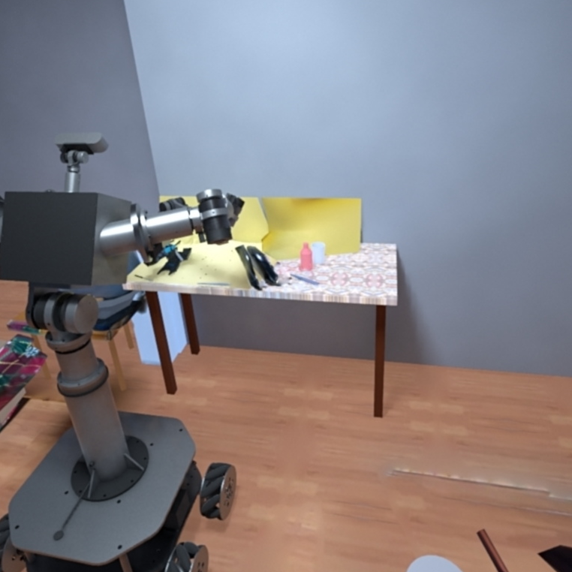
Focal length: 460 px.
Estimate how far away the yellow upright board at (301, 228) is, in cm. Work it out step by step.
True size: about 44.1 cm
Edge pixels: (267, 228), (360, 228)
Size in the image = 360 - 267 = 93 px
Distance from the camera = focal length * true size / size in the image = 460 * 44.1 / 93 = 218.1 cm
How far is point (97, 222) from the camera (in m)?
1.209
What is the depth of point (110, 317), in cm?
220.5
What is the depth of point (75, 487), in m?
1.484
